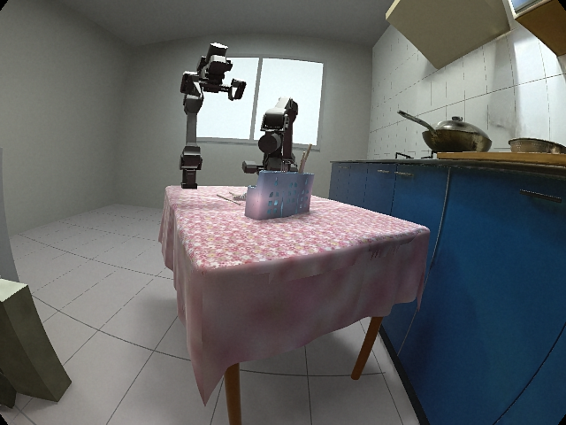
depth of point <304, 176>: 61 cm
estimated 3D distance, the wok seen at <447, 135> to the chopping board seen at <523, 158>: 54 cm
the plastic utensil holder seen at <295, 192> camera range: 60 cm
